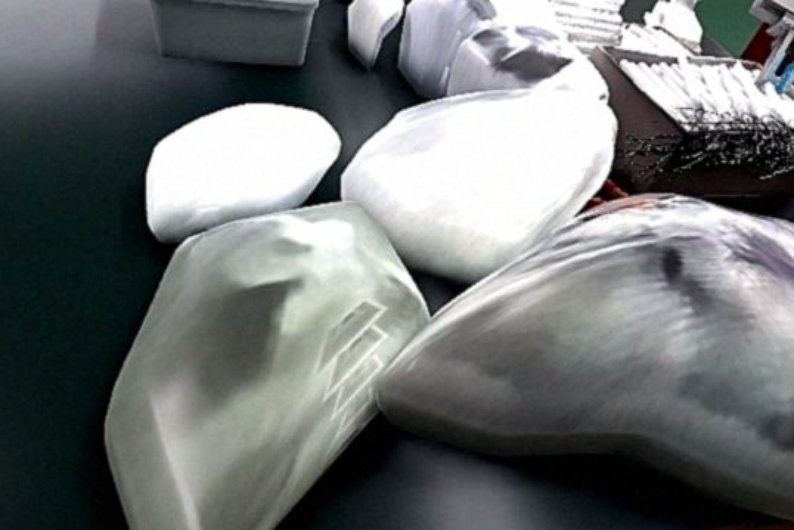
Out of the tub seen at column 220, row 21 and the translucent bag seen at column 230, row 427, the one further from the camera is the tub.
The maximum extent of the translucent bag seen at column 230, row 427 is roughly 27.5 cm.
